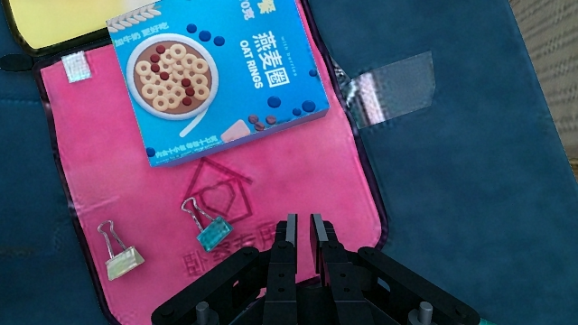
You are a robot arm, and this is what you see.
Tell me how far into the scene the teal binder clip at pixel (218, 232) sits, measured from the camera. Measure in inches. A rough figure will do. Use a full sentence. Answer: The distance between the lens and the teal binder clip at pixel (218, 232) is 11in.
Quick one: depth of the blue food box at pixel (202, 93) (inches)? A rough figure will do. Use a full sentence. Answer: In this image, the depth of the blue food box at pixel (202, 93) is roughly 10in.
what depth is the beige binder clip at pixel (130, 255) at
Measure in inches. A rough figure will do. Use a full sentence. Answer: The distance from the camera to the beige binder clip at pixel (130, 255) is 11in.
Distance of the clear tape at pixel (369, 105) from the lens (inches)? A rough figure will do. Use a full sentence. Answer: The clear tape at pixel (369, 105) appears at a camera distance of 12in.
How far does point (226, 83) lie from the point of view of this shot (inches)? A rough figure will do. Use a full sentence. Answer: By my estimate, point (226, 83) is 10in from the camera.
Please report the distance between the lens and point (128, 41). Measure in inches. A rough figure will do. Use a full sentence. Answer: From where the picture was taken, point (128, 41) is about 10in away.
how far away is the teal binder clip at pixel (218, 232) from the clear tape at pixel (369, 105)
Measure in inches. A rough figure will do. Use a full sentence. Answer: The vector from the clear tape at pixel (369, 105) to the teal binder clip at pixel (218, 232) has a length of 8in.
Which is the far one, point (386, 269) or point (83, 17)? Use a full sentence. Answer: Checking point (386, 269) against point (83, 17), the farther from the camera turns out to be point (83, 17).
